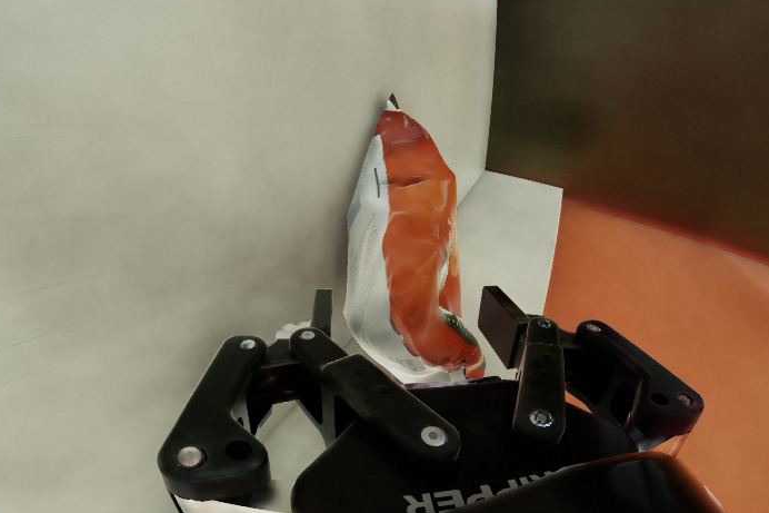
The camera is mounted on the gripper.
| sideways alignment to the point at [520, 220] | 148 mm right. |
| hand-cam up/down offset from the gripper's centerline to the point at [470, 16] | 184 mm up. |
| wrist image vertical delta from the gripper's centerline to the point at [332, 161] | 62 mm up. |
| the point at [332, 161] L/R of the fingertips | Left. |
| the point at [520, 220] approach depth from the jaw tips | 171 mm. |
| the point at [470, 16] lateral position vs fingertips | 86 mm right. |
